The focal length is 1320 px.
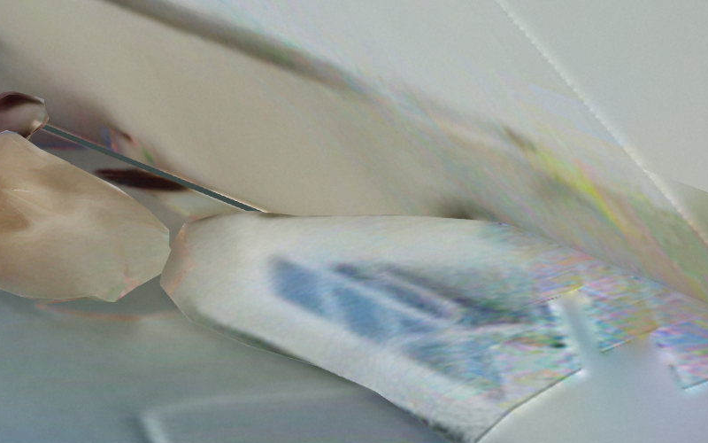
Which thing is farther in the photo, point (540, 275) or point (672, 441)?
point (540, 275)

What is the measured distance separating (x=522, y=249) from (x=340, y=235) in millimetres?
102

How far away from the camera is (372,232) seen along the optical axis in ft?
2.434

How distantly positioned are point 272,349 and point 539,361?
14.2cm

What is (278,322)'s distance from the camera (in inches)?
28.16

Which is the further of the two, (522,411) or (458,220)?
(458,220)

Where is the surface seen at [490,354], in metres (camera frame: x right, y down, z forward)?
(0.072, 0.070, 0.698)

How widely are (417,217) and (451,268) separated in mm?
40

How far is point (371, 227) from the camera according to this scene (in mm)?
744

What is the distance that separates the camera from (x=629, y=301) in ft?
2.368

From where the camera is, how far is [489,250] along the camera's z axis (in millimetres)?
738

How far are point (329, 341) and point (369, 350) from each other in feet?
0.073

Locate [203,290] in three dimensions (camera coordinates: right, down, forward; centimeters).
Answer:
(-8.3, 3.8, 72.9)

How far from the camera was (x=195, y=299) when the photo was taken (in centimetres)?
72.7

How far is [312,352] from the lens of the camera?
27.86 inches

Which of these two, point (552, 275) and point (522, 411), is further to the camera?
point (552, 275)

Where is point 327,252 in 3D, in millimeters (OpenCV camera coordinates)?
(-15, 17, 735)

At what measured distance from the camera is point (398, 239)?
74.0 cm

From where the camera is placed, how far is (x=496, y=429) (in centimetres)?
67.4

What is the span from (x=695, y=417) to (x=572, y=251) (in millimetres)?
115

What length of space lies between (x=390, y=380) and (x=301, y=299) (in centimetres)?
6.8
